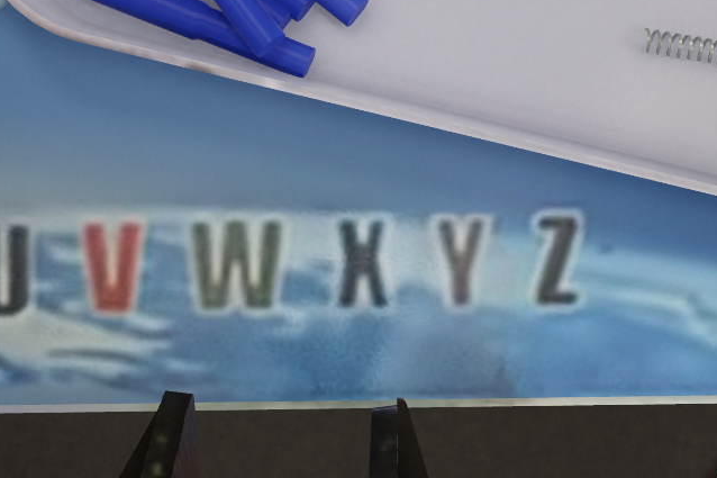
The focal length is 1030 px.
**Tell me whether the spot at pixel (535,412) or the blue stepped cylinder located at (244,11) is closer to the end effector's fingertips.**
the blue stepped cylinder located at (244,11)

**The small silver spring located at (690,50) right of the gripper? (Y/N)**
Y

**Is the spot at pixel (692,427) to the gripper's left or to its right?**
right

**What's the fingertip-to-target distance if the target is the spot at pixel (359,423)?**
12.8 inches

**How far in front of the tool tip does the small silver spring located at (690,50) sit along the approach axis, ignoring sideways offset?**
3.5 inches

